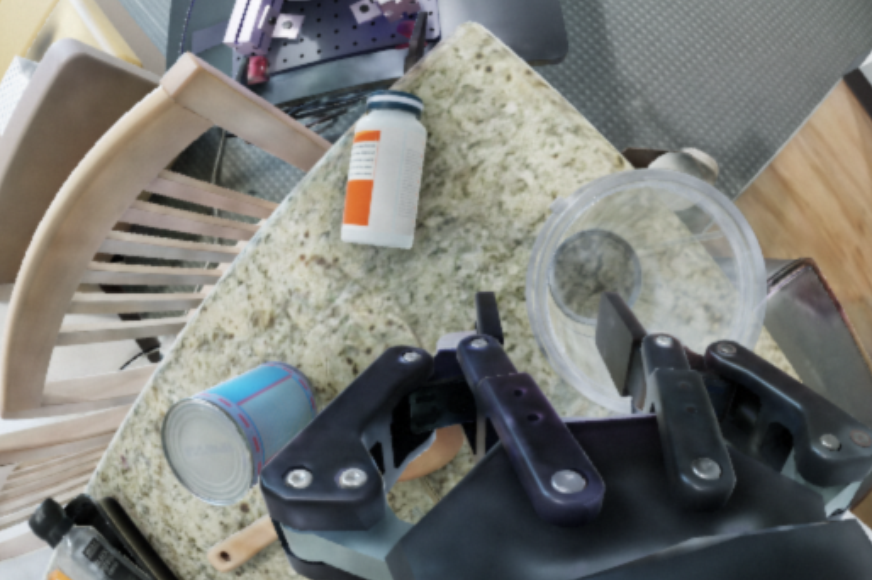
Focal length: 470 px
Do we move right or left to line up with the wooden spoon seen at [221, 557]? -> left
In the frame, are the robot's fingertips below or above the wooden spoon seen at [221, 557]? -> above
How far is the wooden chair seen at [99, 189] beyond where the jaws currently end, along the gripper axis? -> ~16.9 centimeters
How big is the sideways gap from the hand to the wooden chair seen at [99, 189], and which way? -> left 33.9 centimeters
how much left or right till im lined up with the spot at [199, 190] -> left 29.8 centimeters
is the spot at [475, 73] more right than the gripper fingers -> no
